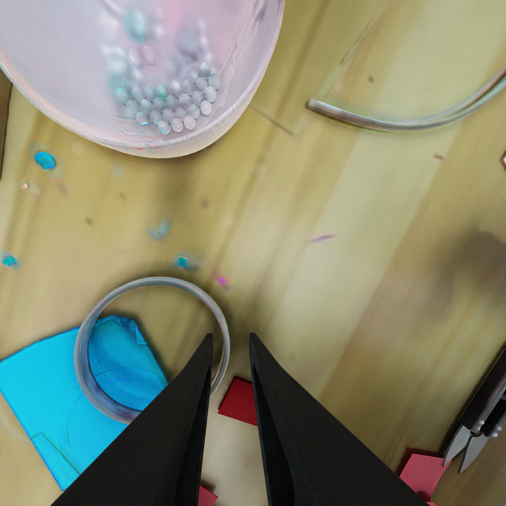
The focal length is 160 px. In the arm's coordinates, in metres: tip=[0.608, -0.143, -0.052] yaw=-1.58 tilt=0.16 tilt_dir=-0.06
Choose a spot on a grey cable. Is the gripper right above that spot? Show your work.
Grey cable: at (361, 122)
Where the gripper would land: (231, 336)
Offset right in the picture ≈ 0.068 m
Offset up in the picture ≈ 0.124 m
Picture right, in the arm's axes = (cos(yaw), sin(yaw)) = (cos(-1.58), sin(-1.58)) = (-0.009, -1.000)
Picture up, in the arm's axes = (-sin(yaw), cos(yaw)) = (1.000, -0.009)
Move = offset right × picture right + offset up × picture up = 0.068 × (-0.009, -1.000) + 0.124 × (1.000, -0.009) = (0.123, -0.069) m
Target = tip + move = (0.608, -0.143) + (0.123, -0.069) = (0.731, -0.212) m
Length of the move = √(0.123² + (-0.069)²) = 0.141 m
Lined up (within 0.02 m)? 0.141 ≥ 0.02, so no
